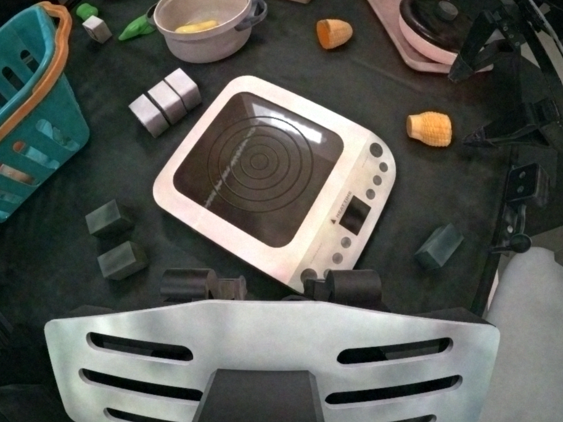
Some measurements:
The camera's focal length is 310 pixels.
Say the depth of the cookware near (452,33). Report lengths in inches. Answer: 11.2 in
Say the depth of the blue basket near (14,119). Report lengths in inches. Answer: 6.8 in
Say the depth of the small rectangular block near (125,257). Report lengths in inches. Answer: 9.3 in
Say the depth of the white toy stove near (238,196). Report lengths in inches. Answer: 9.7 in
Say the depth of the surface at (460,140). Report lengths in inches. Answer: 11.7 in
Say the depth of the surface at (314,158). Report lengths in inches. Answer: 10.0 in
